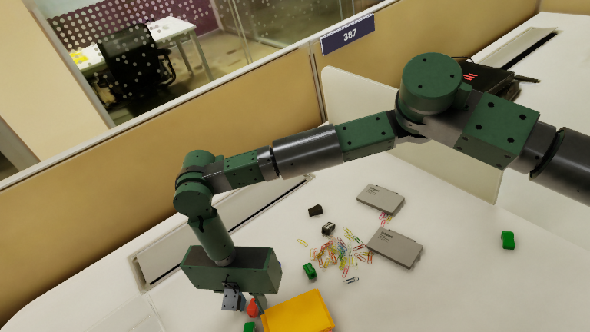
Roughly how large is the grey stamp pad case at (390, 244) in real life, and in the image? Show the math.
True size ≈ 9.8 cm
Edges: (373, 235), (417, 258)
Size in the image = √((417 - 373)² + (258 - 235)²) = 50 px
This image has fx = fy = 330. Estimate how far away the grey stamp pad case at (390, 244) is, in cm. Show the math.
Depth = focal length · true size / size in the image = 330 · 9.8 / 50 = 64.7 cm
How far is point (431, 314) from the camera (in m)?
0.56
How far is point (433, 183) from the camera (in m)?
0.79
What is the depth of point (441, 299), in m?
0.58
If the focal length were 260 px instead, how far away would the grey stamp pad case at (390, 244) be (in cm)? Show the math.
Depth = focal length · true size / size in the image = 260 · 9.8 / 50 = 51.0 cm
